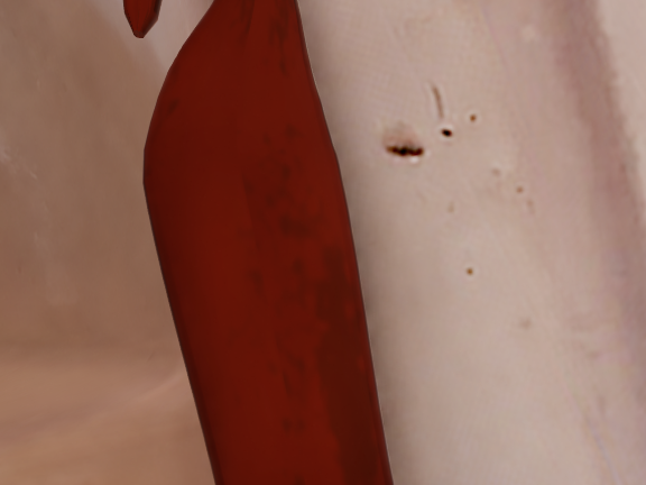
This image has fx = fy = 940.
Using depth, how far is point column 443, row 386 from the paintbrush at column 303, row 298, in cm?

4.1 centimetres

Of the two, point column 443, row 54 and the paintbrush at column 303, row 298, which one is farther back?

point column 443, row 54

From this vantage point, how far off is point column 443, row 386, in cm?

14.8 centimetres

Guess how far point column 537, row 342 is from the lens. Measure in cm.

14.8 centimetres

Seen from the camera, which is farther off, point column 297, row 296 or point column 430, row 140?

point column 430, row 140

